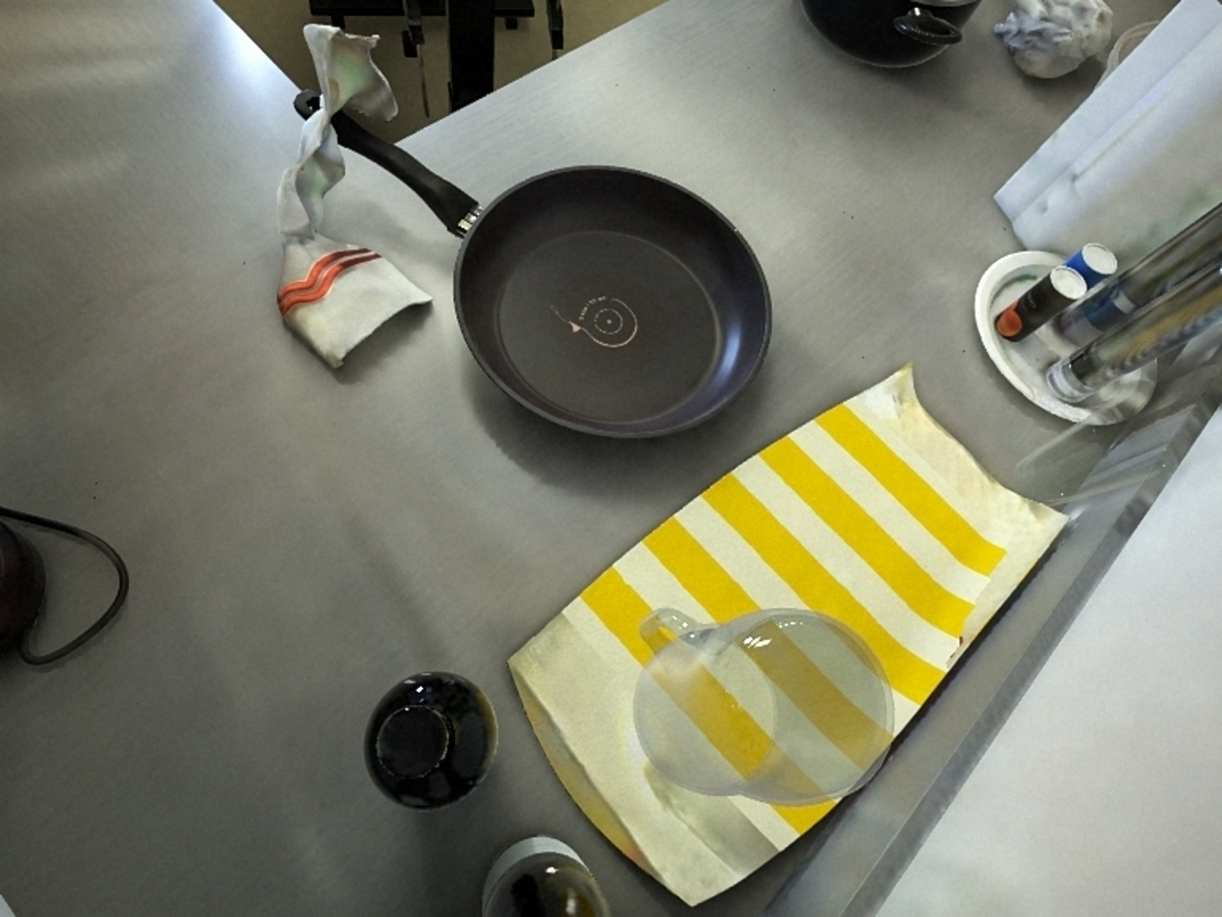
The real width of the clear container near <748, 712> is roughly 4 inches.
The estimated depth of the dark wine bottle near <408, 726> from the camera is 11 inches.
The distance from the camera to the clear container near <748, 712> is 15 inches.
